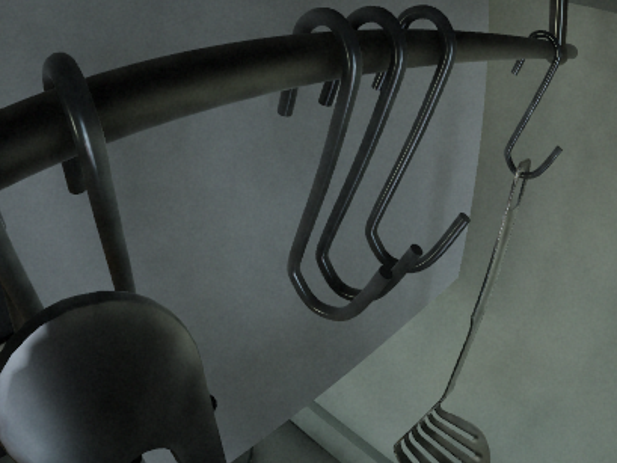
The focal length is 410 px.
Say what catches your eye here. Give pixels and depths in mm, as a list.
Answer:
- silver utensil [73,382]: 33 mm

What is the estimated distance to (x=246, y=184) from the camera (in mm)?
161

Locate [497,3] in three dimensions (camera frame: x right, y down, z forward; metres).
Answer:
(0.140, -0.173, 0.252)

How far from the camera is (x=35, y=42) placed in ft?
0.29

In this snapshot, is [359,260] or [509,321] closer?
[359,260]

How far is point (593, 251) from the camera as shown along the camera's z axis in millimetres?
268

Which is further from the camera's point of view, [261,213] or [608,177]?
[608,177]

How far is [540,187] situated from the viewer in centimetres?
28.7

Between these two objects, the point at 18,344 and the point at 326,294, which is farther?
the point at 326,294

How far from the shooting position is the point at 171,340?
0.133ft

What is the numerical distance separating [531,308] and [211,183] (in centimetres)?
30.9

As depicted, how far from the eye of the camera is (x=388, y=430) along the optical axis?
570 millimetres

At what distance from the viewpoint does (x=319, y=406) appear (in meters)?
0.70

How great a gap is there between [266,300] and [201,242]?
0.173 feet

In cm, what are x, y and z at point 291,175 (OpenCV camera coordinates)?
(-0.7, -2.4, 17.7)

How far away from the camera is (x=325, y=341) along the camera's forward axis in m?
0.24

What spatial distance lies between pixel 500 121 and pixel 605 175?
92 mm

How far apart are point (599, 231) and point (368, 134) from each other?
10.71 inches
